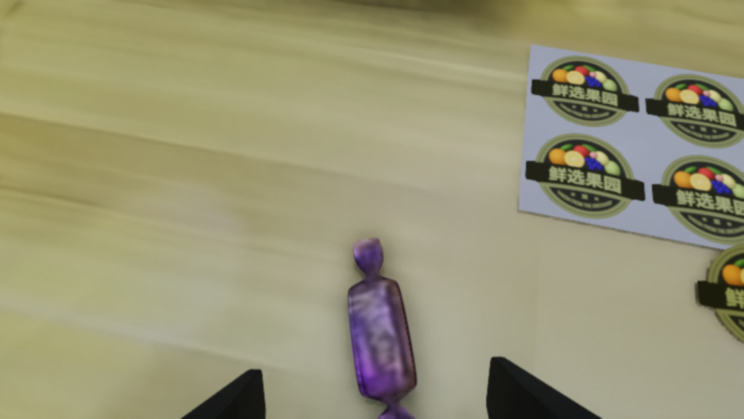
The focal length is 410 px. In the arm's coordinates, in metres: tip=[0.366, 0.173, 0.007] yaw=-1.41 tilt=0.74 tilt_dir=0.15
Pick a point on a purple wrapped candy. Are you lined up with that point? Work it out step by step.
Purple wrapped candy: at (390, 367)
Where the gripper would land if lowered vertically: (372, 389)
Error right in the image ≈ 0.006 m
Error up in the image ≈ 0.007 m
Image right, in the arm's axes = (cos(yaw), sin(yaw)) = (cos(-1.41), sin(-1.41)) = (0.160, -0.987)
Image up, in the arm's axes = (-sin(yaw), cos(yaw)) = (0.987, 0.160)
Move = error right × image right + error up × image up = 0.006 × (0.160, -0.987) + 0.007 × (0.987, 0.160) = (0.008, -0.005) m
New position = tip + move = (0.366, 0.173) + (0.008, -0.005) = (0.374, 0.168) m
Distance to move = √(0.008² + (-0.005)²) = 0.009 m
Lined up (within 0.02 m)? 0.009 < 0.02, so yes
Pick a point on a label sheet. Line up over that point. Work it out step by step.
Label sheet: at (622, 177)
Where the gripper would land if lowered vertically: (372, 389)
Error right in the image ≈ 0.122 m
Error up in the image ≈ 0.094 m
Image right, in the arm's axes = (cos(yaw), sin(yaw)) = (cos(-1.41), sin(-1.41)) = (0.160, -0.987)
Image up, in the arm's axes = (-sin(yaw), cos(yaw)) = (0.987, 0.160)
Move = error right × image right + error up × image up = 0.122 × (0.160, -0.987) + 0.094 × (0.987, 0.160) = (0.112, -0.105) m
New position = tip + move = (0.366, 0.173) + (0.112, -0.105) = (0.478, 0.068) m
Distance to move = √(0.112² + (-0.105)²) = 0.154 m
Lined up already (within 0.02 m)? 0.154 ≥ 0.02, so no
